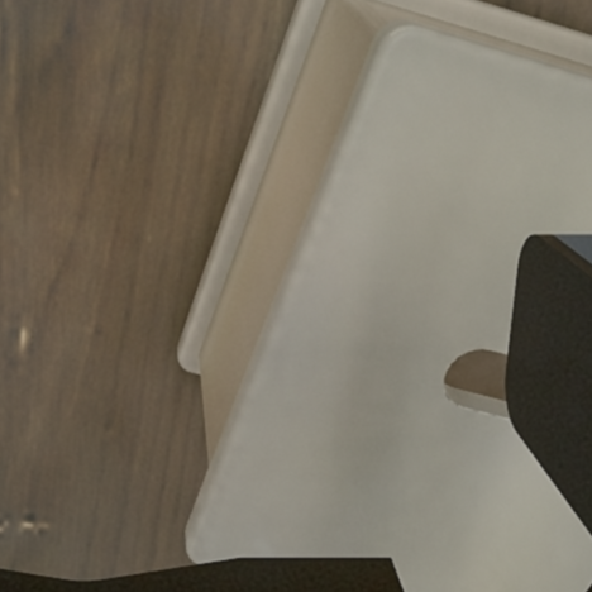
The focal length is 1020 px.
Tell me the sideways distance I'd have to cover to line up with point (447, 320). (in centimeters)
right by 7.2 cm
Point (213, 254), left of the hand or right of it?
right
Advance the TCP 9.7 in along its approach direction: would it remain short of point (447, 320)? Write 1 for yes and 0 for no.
0
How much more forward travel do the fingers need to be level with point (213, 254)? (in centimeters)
roughly 22.0 cm
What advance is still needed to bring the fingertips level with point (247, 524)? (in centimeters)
roughly 12.2 cm
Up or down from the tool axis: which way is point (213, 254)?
down
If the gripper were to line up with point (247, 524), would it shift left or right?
right
